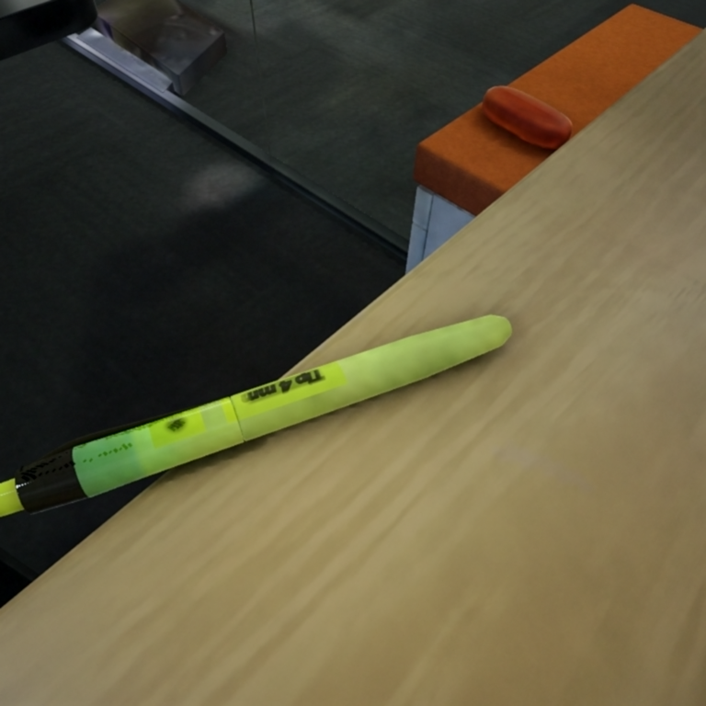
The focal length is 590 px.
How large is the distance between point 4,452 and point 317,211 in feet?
2.481

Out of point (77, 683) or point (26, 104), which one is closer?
point (77, 683)

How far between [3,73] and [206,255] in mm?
944

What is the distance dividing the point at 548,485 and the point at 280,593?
7.3cm

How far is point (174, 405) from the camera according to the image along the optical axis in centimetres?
98.7

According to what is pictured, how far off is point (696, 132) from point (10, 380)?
106.7 centimetres

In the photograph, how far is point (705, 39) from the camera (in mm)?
302

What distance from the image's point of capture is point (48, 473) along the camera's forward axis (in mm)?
139

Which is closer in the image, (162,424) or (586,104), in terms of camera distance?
(162,424)

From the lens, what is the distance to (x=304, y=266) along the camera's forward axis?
3.894 ft

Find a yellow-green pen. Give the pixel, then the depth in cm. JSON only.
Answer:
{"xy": [292, 407], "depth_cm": 15.4}

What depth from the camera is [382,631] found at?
0.132m

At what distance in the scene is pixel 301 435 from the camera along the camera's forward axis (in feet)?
0.528

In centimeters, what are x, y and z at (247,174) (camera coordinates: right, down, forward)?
(-24.4, -41.4, 135.8)

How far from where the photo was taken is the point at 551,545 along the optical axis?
145mm

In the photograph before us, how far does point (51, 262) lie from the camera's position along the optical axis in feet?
3.862

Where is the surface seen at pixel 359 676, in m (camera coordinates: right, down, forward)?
(0.001, 0.070, 0.127)

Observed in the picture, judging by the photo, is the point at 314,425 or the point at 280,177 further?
the point at 280,177
